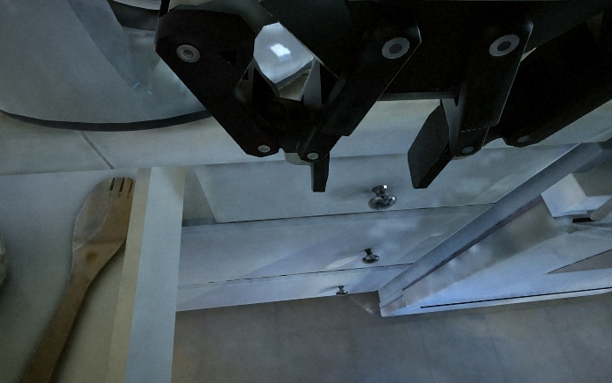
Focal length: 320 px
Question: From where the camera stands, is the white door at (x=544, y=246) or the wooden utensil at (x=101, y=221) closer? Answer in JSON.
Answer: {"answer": "wooden utensil"}

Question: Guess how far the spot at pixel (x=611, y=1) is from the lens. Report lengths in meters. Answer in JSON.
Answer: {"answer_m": 0.072}

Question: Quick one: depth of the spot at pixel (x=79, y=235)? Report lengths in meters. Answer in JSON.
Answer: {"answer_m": 0.339}

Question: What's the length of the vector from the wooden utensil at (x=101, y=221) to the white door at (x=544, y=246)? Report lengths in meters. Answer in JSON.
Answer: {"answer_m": 0.543}

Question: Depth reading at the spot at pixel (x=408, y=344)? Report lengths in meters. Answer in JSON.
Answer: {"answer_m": 1.008}

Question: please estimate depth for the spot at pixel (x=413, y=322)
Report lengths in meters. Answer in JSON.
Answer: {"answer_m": 1.039}

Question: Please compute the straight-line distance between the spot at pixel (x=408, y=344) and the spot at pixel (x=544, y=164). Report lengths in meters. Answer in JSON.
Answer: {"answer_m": 0.838}

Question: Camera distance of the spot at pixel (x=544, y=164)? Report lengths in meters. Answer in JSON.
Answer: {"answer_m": 0.344}

